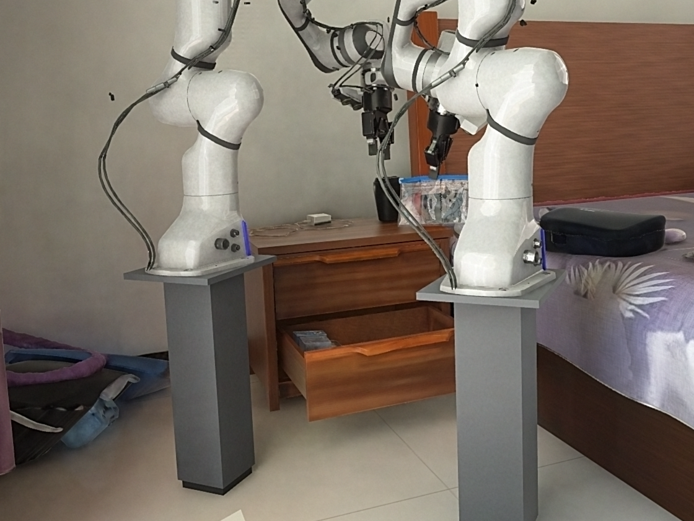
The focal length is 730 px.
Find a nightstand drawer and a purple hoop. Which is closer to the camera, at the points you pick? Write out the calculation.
Nightstand drawer: at (318, 276), depth ≈ 189.7 cm
Purple hoop: at (30, 378), depth ≈ 167.7 cm
Comparison: 167.7 < 189.7
Closer: purple hoop
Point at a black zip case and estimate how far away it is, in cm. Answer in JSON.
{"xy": [599, 227], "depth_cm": 153.8}
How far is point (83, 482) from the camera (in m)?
1.553
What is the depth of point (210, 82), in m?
1.419
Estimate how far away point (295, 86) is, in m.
2.202
